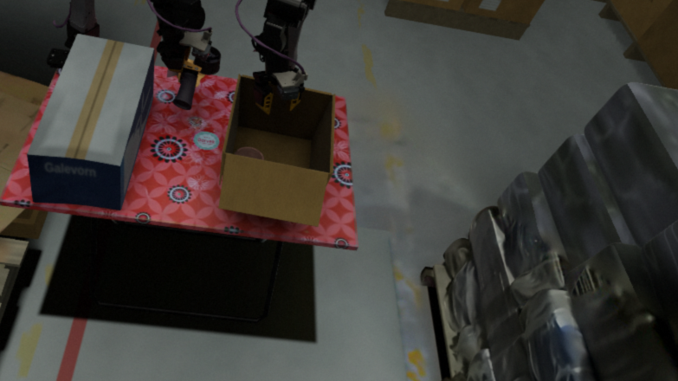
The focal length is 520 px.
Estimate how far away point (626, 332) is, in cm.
129.1
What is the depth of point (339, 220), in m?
1.447
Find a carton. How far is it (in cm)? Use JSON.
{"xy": [98, 93], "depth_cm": 130.9}
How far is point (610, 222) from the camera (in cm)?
143.6
